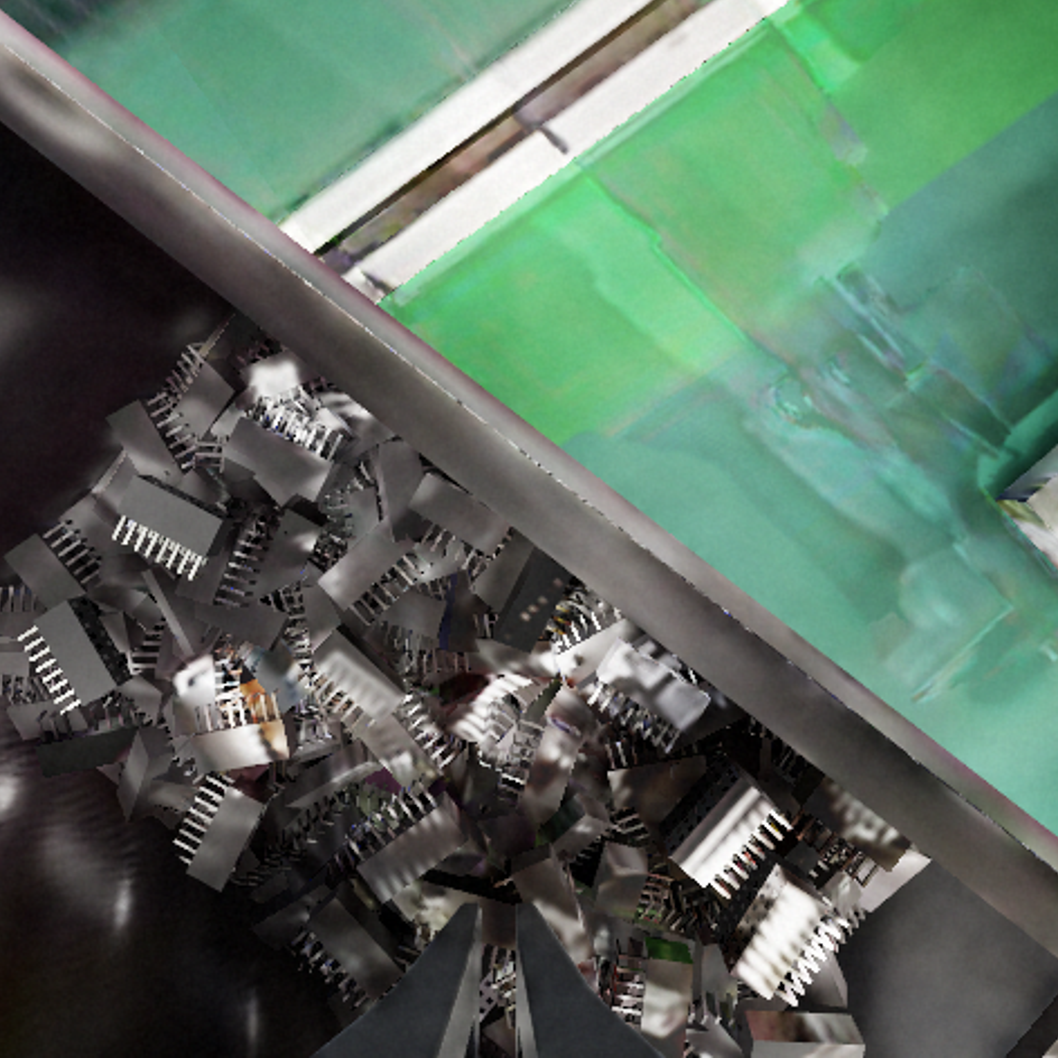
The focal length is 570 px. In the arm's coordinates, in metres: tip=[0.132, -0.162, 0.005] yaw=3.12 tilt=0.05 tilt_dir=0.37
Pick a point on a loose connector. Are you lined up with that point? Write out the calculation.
Loose connector: at (662, 695)
Where the gripper would land: (507, 824)
Error right in the image ≈ 0.031 m
Error up in the image ≈ 0.033 m
Image right, in the arm's axes = (cos(yaw), sin(yaw)) = (cos(3.12), sin(3.12)) = (-1.000, 0.022)
Image up, in the arm's axes = (-sin(yaw), cos(yaw)) = (-0.022, -1.000)
Move = error right · image right + error up · image up = 0.031 · (-1.000, 0.022) + 0.033 · (-0.022, -1.000) = (-0.032, -0.032) m
Goal = tip + move = (0.132, -0.162) + (-0.032, -0.032) = (0.100, -0.194) m
Length of the move = √((-0.032)² + (-0.032)²) = 0.045 m
Lined up (within 0.02 m)? 0.045 ≥ 0.02, so no
